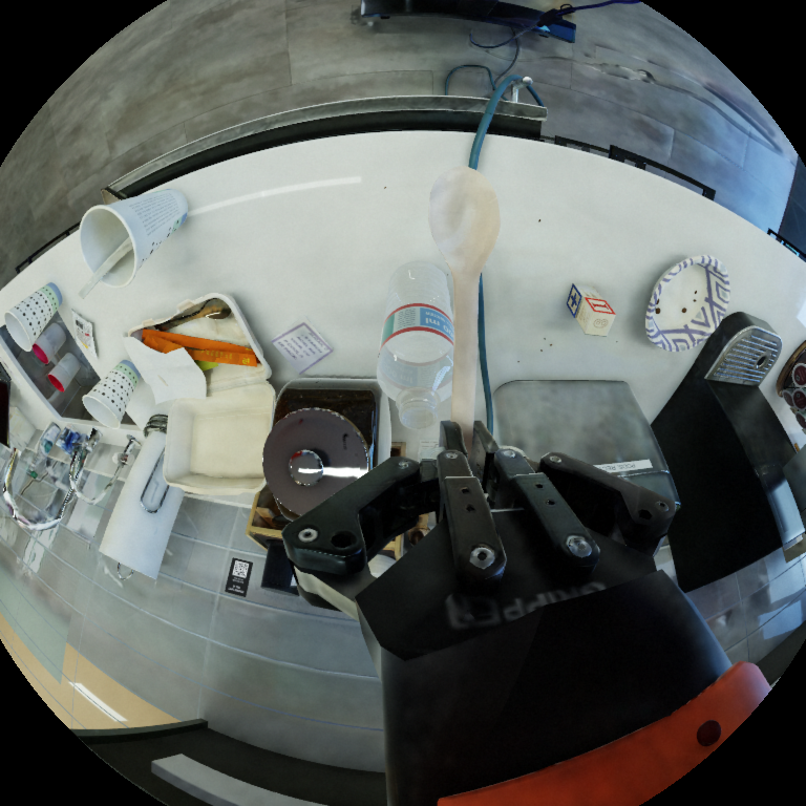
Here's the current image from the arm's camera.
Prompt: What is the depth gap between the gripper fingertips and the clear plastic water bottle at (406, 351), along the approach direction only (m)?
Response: About 0.064m

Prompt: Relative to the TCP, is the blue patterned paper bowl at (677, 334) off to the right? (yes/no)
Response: Yes

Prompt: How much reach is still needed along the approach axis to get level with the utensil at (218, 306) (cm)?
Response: About 22.8cm

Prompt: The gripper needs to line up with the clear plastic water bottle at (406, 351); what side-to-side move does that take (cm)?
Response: 2.5cm left

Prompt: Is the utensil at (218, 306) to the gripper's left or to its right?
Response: Left

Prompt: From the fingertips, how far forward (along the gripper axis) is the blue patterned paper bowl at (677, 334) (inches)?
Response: About 7.1in

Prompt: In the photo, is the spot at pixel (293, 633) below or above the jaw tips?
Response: Below

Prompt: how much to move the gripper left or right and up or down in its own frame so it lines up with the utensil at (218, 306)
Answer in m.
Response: 0.261m left; 0.076m up

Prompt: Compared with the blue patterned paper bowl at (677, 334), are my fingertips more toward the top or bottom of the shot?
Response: Bottom

